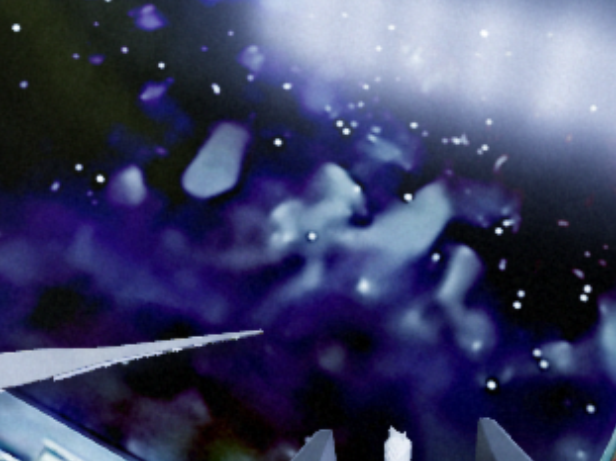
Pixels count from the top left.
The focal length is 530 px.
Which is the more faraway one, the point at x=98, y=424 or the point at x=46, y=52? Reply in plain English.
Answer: In terms of distance to the camera, between the point at x=98, y=424 and the point at x=46, y=52 the larger belongs to the point at x=46, y=52.
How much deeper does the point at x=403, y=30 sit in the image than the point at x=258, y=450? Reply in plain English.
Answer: Compared with the point at x=258, y=450, the point at x=403, y=30 is farther from the lens by 2.5 cm.
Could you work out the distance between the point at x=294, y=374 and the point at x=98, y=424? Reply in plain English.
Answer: The Euclidean distance from the point at x=294, y=374 to the point at x=98, y=424 measures 4.9 cm.
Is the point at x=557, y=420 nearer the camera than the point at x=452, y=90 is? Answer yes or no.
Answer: Yes
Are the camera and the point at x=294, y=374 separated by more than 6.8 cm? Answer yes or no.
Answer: Yes
